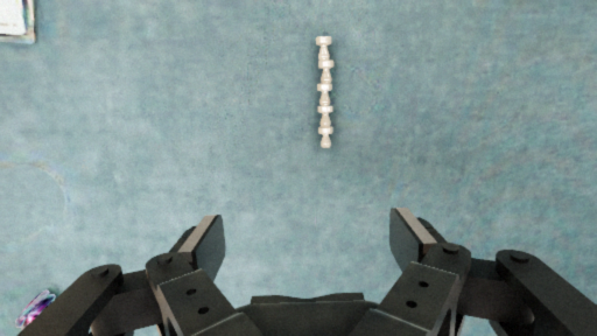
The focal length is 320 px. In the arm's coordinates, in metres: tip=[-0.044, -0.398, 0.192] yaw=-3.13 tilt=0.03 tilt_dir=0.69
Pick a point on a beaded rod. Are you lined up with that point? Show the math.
Beaded rod: at (323, 128)
Where the gripper would land: (307, 164)
Gap right in the picture ≈ 0.014 m
Gap up in the picture ≈ 0.032 m
Picture right, in the arm's axes = (cos(yaw), sin(yaw)) = (cos(-3.13), sin(-3.13)) = (-1.000, -0.012)
Picture up, in the arm's axes = (-sin(yaw), cos(yaw)) = (0.012, -1.000)
Move = gap right × picture right + gap up × picture up = 0.014 × (-1.000, -0.012) + 0.032 × (0.012, -1.000) = (-0.014, -0.032) m
Goal = tip + move = (-0.044, -0.398) + (-0.014, -0.032) = (-0.058, -0.430) m
Distance to move = √((-0.014)² + (-0.032)²) = 0.035 m
Lined up (within 0.02 m)? 0.035 ≥ 0.02, so no
